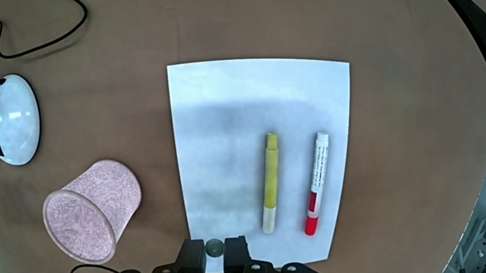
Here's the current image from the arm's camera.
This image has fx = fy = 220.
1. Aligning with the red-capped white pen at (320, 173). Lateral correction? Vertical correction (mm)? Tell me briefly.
About 123 mm right and 52 mm up.
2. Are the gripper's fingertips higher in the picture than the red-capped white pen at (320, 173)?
No.
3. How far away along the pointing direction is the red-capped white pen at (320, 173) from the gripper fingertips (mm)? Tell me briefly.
Around 86 mm to go.
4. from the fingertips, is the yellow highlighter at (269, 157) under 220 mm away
Yes
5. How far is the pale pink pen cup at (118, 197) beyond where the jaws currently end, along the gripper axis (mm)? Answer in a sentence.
It's 47 mm.
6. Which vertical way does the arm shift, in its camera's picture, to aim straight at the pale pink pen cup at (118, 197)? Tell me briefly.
Up, in the camera frame.
